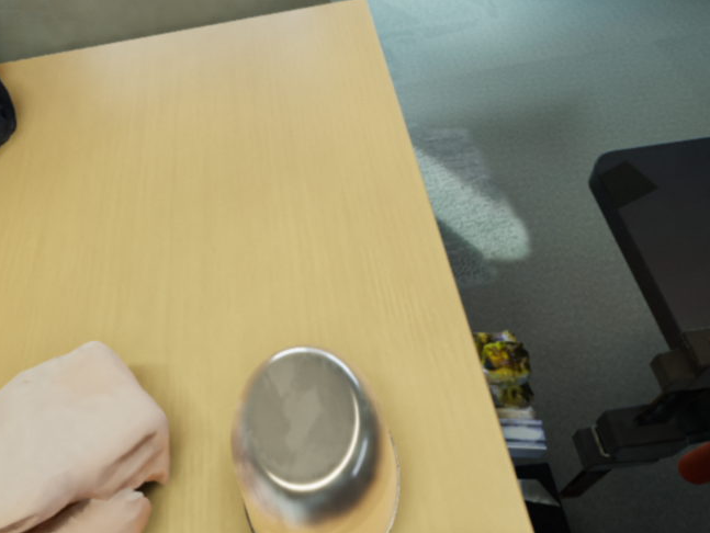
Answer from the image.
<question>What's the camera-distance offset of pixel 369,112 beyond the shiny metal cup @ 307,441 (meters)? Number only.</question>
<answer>0.206</answer>
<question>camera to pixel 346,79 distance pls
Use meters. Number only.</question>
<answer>0.431</answer>
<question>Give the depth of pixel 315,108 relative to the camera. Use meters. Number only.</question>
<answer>0.413</answer>
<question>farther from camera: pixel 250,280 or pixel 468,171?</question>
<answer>pixel 468,171</answer>
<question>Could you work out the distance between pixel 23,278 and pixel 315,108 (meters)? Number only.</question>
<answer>0.233</answer>
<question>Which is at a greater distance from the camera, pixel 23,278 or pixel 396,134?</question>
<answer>pixel 396,134</answer>
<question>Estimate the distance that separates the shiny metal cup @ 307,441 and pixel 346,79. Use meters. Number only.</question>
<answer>0.311</answer>
